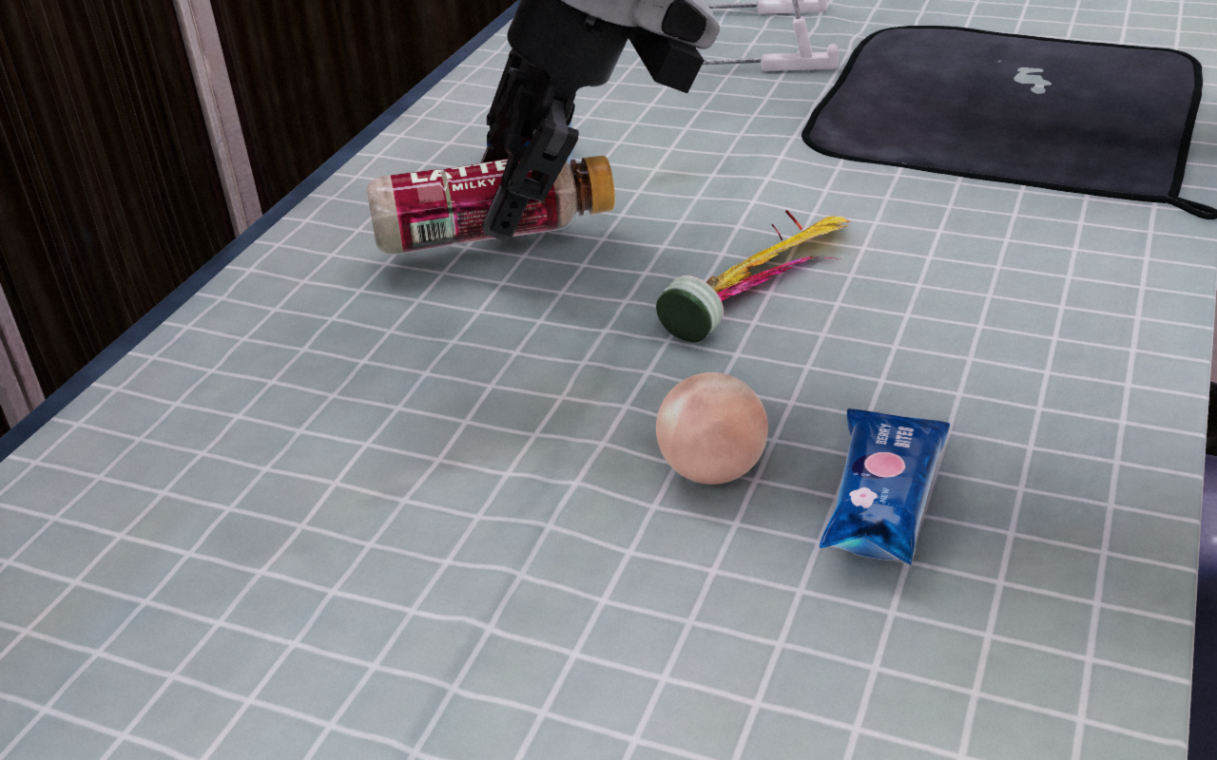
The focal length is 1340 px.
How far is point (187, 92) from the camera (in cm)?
154.8
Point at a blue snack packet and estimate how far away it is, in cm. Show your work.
Position in the image: (895, 486)
Edge pixels: (842, 476), (927, 494)
Span in the image = sqrt((927 - 842)^2 + (494 - 476)^2) = 87 px
True span: about 4.5 cm
Depth = focal length * true span / span in the image = 1340 * 4.5 / 87 = 69.3 cm
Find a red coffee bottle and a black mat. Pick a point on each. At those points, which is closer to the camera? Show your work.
Red coffee bottle: pixel (457, 205), depth: about 92.2 cm
Black mat: pixel (1135, 133), depth: about 106.6 cm
Comparison: 92.2 < 106.6
Closer: red coffee bottle
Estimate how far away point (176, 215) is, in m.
1.56
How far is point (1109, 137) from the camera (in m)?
1.06
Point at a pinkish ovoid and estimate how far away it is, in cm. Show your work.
Position in the image: (691, 426)
Edge pixels: (712, 372), (712, 484)
Span in the image = 484 - 372 = 112 px
True span: about 6.2 cm
Depth = focal length * true span / span in the image = 1340 * 6.2 / 112 = 74.2 cm
